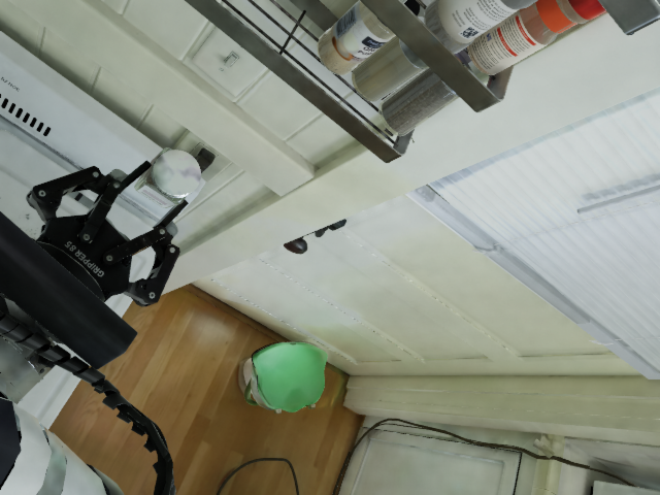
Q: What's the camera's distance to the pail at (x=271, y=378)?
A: Approximately 168.4 centimeters.
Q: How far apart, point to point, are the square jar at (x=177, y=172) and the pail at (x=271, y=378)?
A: It's about 131.4 centimeters.
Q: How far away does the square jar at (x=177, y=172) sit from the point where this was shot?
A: That's 46.7 centimeters.
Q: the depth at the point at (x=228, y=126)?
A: I'd say 71.5 centimeters.
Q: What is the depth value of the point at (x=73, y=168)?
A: Close to 83.2 centimeters.
